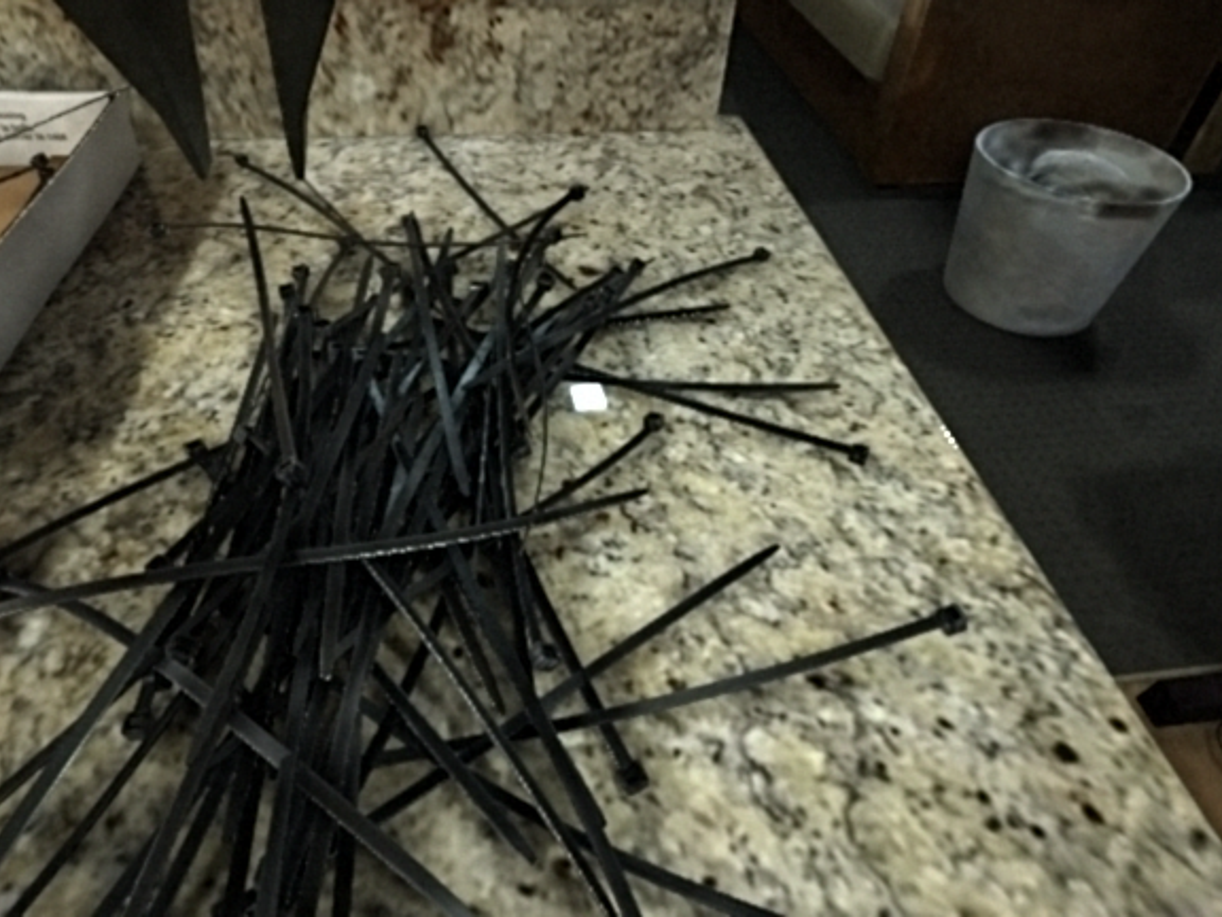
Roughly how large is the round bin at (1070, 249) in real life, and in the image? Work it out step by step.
Actual span ≈ 49.0 cm
Edges: (1042, 334), (1091, 125)
Span in the image = √((1091 - 1042)² + (334 - 125)²) = 215 px
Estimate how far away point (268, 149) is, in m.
0.489
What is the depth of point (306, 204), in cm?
44.6
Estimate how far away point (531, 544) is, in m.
0.288
